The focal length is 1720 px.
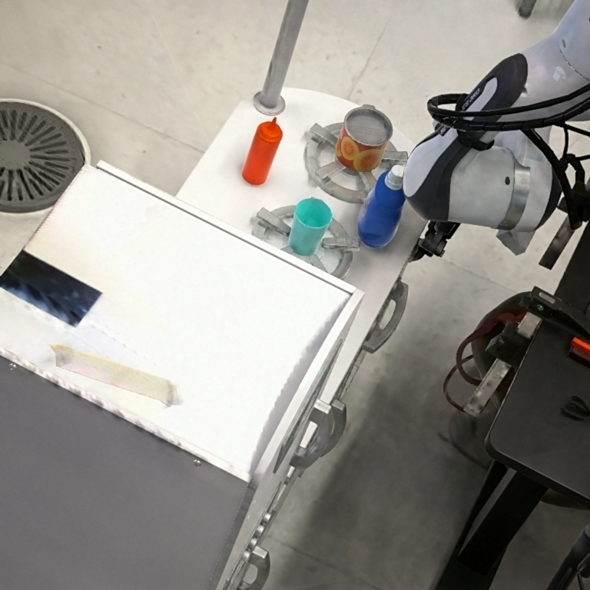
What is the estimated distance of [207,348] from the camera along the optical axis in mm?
1629

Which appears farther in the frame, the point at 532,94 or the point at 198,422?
the point at 532,94

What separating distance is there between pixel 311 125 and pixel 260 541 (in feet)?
1.863

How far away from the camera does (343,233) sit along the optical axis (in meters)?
2.218

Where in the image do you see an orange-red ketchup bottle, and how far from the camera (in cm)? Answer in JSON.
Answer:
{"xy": [254, 169], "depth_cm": 222.3}

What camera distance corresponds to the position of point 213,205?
7.267ft

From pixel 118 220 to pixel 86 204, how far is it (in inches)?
1.41

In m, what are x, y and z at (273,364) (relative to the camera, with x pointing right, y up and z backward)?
(-0.021, -0.066, -1.634)

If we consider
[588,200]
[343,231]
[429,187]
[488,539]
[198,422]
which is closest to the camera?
[198,422]

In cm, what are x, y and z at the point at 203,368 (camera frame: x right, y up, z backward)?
(-8.6, -6.9, -161.5)

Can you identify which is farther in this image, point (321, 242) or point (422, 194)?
point (321, 242)

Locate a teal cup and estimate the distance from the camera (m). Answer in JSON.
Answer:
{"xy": [310, 236], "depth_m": 2.141}

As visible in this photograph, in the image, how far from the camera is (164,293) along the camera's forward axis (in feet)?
5.429

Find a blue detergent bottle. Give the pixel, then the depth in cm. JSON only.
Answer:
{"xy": [388, 216], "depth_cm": 217.7}

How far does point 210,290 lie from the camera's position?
1669 millimetres

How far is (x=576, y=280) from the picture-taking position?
6.363 feet

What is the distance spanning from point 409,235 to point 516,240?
0.184 meters

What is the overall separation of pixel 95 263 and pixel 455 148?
0.473 metres

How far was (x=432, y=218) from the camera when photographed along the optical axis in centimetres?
199.1

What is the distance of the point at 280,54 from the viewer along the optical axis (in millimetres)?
2239

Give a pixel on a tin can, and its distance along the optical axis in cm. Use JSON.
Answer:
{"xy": [362, 158], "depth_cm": 224.3}
